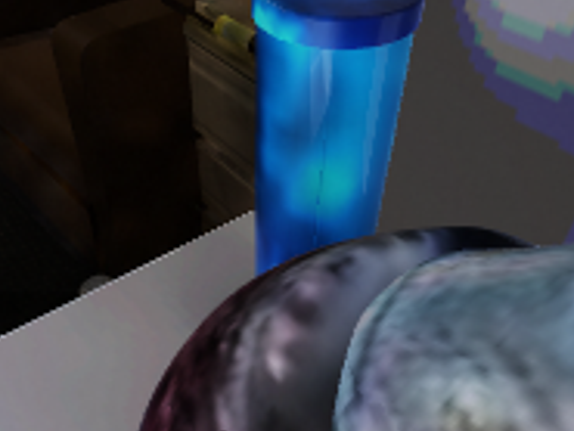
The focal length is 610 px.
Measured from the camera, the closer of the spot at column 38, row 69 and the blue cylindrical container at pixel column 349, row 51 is the blue cylindrical container at pixel column 349, row 51.
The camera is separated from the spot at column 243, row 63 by 87 centimeters.
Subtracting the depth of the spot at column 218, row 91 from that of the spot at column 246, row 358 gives -77 centimeters.
